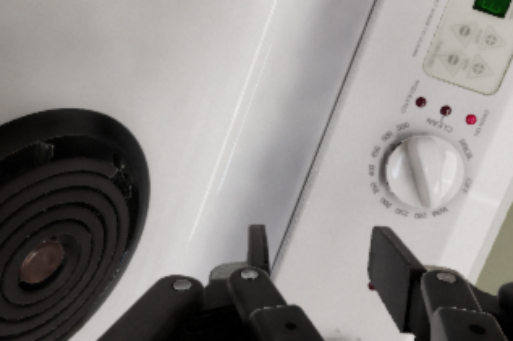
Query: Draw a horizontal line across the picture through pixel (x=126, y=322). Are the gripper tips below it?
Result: No.
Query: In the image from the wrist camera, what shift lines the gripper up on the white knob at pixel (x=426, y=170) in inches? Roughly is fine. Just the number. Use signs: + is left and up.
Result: (-4, 0)
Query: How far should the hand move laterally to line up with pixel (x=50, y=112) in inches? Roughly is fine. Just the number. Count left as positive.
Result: 5
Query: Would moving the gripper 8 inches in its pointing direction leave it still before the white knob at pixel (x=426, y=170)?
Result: No.
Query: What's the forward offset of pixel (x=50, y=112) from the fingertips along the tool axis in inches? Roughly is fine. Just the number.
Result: 3
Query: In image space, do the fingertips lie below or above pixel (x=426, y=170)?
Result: Below.
